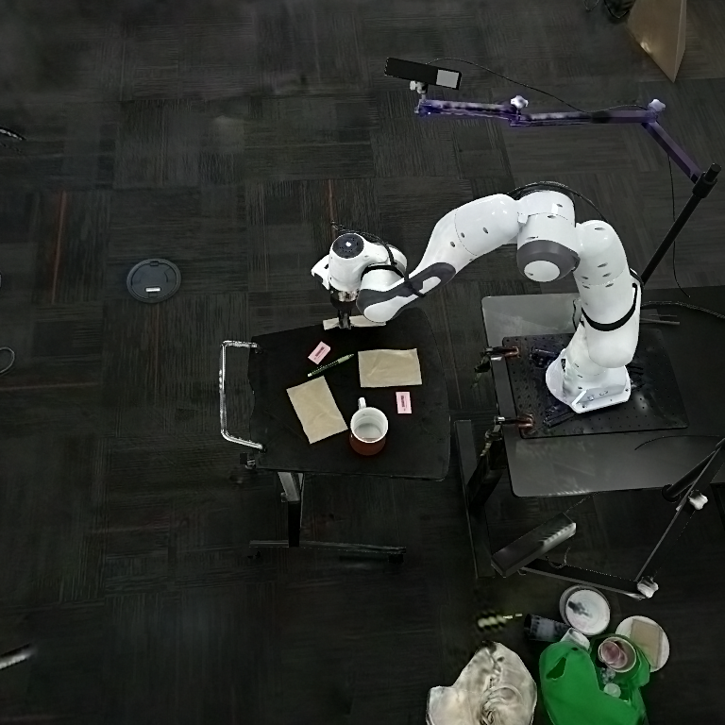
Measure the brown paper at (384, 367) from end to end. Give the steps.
Real size ≈ 16.3 cm
Edges: (359, 369), (419, 365)
Apparent size = √((419 - 359)² + (369 - 365)²) = 60 px
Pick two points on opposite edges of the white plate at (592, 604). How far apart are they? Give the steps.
Real size ≈ 15.6 cm
Edges: (588, 590), (588, 635)
Apparent size = 635 - 590 = 45 px
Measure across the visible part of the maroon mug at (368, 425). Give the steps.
Real size ≈ 12.6 cm
Edges: (363, 454), (372, 407)
Apparent size = √((372 - 363)² + (454 - 407)²) = 48 px
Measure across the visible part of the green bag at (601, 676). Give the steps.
Real size ≈ 38.4 cm
Edges: (539, 676), (649, 676)
Apparent size = 649 - 539 = 110 px
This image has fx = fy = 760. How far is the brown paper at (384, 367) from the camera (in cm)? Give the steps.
Distance from the camera = focal length × real size / apparent size = 760 × 16.3 / 60 = 206.5 cm
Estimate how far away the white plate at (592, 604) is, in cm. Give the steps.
Distance from the camera = focal length × real size / apparent size = 760 × 15.6 / 45 = 263.5 cm
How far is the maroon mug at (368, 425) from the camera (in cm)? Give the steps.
Distance from the camera = focal length × real size / apparent size = 760 × 12.6 / 48 = 199.5 cm
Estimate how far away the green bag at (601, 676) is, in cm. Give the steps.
Distance from the camera = focal length × real size / apparent size = 760 × 38.4 / 110 = 265.3 cm
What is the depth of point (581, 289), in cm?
162.3
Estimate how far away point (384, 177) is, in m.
3.667
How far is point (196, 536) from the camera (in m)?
2.811
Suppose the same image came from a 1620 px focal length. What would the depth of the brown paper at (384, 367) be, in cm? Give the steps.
Distance from the camera = focal length × real size / apparent size = 1620 × 16.3 / 60 = 440.1 cm
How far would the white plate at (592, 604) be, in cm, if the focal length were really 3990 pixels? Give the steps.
Distance from the camera = focal length × real size / apparent size = 3990 × 15.6 / 45 = 1383.2 cm
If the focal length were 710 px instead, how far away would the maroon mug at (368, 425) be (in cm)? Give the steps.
Distance from the camera = focal length × real size / apparent size = 710 × 12.6 / 48 = 186.4 cm
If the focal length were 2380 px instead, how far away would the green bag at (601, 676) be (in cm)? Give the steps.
Distance from the camera = focal length × real size / apparent size = 2380 × 38.4 / 110 = 830.8 cm
